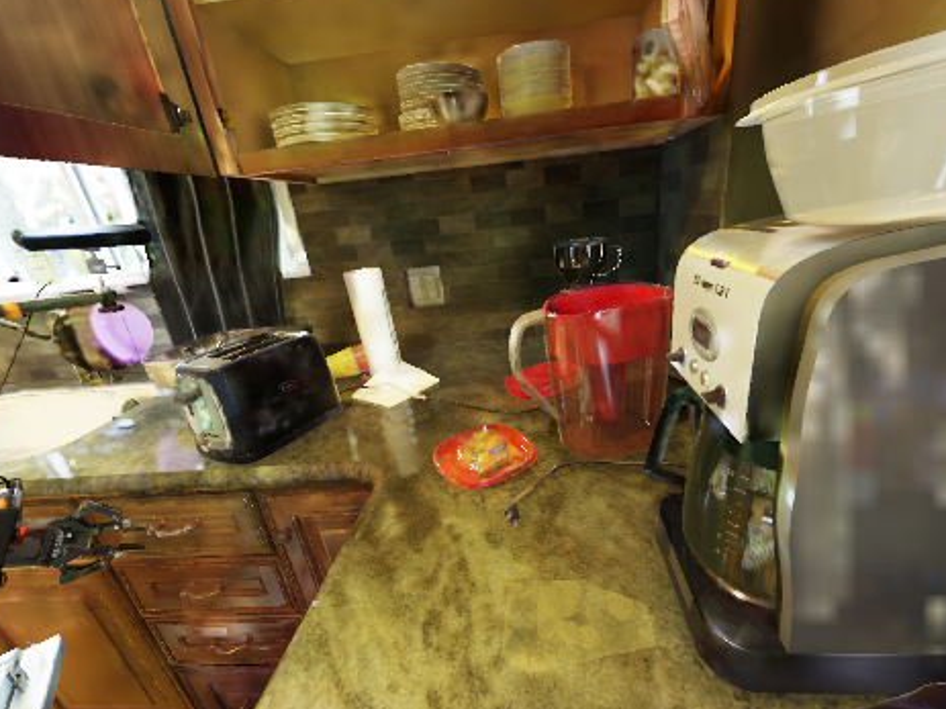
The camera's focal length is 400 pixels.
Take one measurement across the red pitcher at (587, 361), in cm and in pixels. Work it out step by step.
True size: about 28.5 cm
Opposite edges: (580, 457), (594, 284)
Size in the image = sqrt((594 - 580)^2 + (457 - 284)^2) = 174 px
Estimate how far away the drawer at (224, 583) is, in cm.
88.7
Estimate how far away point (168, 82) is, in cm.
68.1
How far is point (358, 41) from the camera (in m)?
0.932
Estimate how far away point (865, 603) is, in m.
0.290
